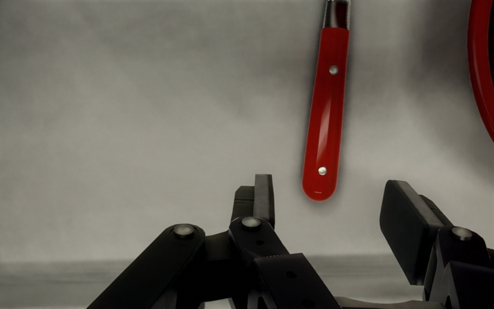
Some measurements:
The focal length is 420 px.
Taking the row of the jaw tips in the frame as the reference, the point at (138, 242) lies below it.
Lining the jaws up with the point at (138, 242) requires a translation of 9.2 centimetres left and 5.2 centimetres down.
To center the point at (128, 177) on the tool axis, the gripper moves 9.7 centimetres left and 1.6 centimetres down.
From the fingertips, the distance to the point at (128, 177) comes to 11.3 centimetres.
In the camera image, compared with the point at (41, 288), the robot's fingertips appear higher.
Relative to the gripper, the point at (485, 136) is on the right.
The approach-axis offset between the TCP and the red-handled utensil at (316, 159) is 4.7 centimetres.
